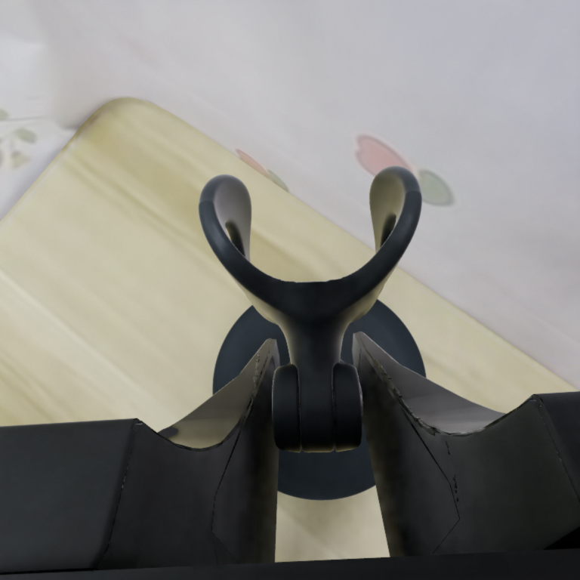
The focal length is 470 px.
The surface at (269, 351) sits 5 inches from the camera.
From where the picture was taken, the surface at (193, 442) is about 3 inches away.
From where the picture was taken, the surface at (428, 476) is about 3 inches away.
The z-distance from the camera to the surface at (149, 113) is 15 inches.
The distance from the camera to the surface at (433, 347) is 13 inches.
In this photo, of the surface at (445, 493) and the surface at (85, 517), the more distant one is the surface at (445, 493).
